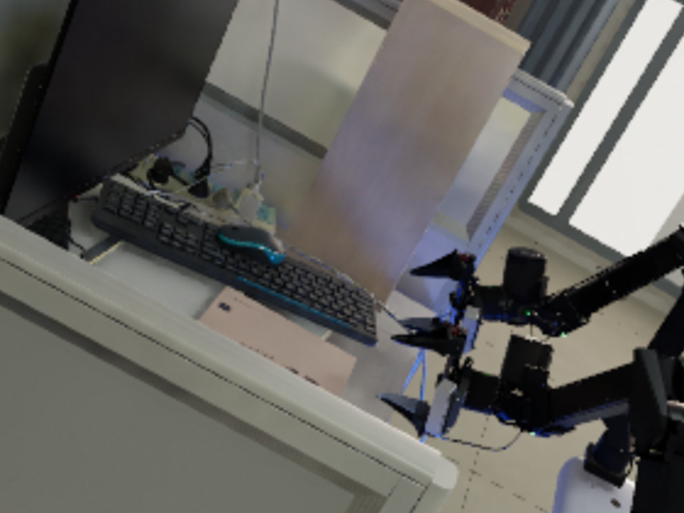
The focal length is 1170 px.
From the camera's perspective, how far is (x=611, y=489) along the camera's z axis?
182.6cm

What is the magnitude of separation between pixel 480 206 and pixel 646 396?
79.0 cm

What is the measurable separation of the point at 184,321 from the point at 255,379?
0.212 feet

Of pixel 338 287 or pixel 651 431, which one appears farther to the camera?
pixel 338 287

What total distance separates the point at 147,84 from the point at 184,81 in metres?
0.15

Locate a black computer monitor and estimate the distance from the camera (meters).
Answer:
[116,23], 1.377 meters

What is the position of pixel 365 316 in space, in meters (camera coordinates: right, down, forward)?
(0.037, 0.091, 1.787)

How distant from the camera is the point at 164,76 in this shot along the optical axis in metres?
1.64

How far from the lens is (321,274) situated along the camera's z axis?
1.83 metres

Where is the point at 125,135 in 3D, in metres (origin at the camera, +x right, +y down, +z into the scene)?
(-0.287, -0.162, 1.612)

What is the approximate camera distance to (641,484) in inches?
50.65

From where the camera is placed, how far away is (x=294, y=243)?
199.4cm

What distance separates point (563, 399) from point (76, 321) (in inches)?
31.86

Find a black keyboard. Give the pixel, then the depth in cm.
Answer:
(147, 223), 169.7 cm

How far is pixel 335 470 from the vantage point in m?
0.80

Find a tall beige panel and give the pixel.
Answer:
[389,181]

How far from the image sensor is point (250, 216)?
1994mm

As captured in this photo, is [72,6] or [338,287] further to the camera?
[338,287]

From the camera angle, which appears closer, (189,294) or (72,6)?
(72,6)

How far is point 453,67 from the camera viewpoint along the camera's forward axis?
71.85 inches
